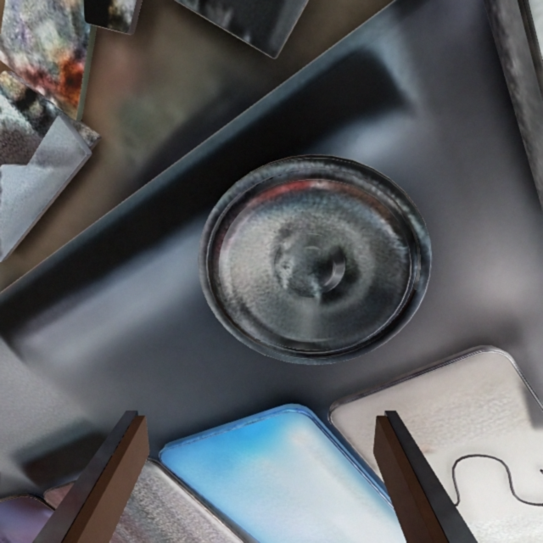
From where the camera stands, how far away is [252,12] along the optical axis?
9.2cm

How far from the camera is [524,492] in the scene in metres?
0.147

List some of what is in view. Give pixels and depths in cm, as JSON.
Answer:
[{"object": "dark grey round disc", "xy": [313, 273], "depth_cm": 8.7}]

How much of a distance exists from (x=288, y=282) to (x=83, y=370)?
10.8 centimetres

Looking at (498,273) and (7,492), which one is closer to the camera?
(498,273)

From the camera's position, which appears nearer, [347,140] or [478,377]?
[347,140]

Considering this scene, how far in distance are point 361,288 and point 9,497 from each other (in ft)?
0.771

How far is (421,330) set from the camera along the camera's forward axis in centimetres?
12.1

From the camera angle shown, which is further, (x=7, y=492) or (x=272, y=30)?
(x=7, y=492)

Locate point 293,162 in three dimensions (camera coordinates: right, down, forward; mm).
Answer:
(5, -23, 72)

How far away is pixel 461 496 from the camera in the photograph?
0.500ft

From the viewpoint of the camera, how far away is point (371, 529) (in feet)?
0.553

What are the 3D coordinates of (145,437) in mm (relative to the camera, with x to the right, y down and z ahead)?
(-41, 54, 111)

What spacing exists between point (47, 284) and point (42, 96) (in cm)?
6.9

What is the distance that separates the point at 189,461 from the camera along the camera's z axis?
0.158 metres

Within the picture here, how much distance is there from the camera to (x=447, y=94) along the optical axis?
0.088m

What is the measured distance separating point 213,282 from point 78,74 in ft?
0.306

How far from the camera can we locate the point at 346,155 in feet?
0.319
